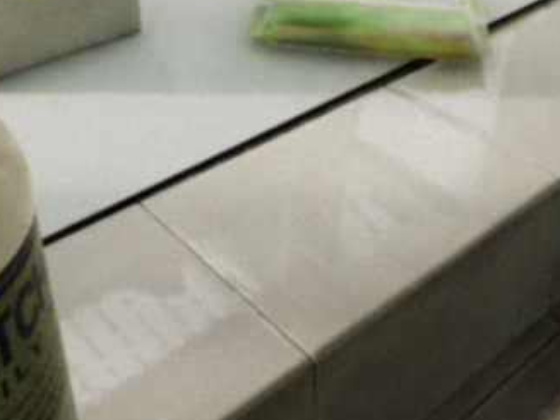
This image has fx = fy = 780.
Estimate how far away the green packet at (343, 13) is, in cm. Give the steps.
Actual span ≈ 13.3 cm
Edges: (257, 6), (486, 26)
Apparent span = √((486 − 257)² + (26 − 6)²) = 230 px
Depth = focal length × actual span / apparent span = 780 × 13.3 / 230 = 45.1 cm
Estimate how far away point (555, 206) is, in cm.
35.1
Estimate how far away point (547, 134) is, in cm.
37.5
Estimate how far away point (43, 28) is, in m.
0.415
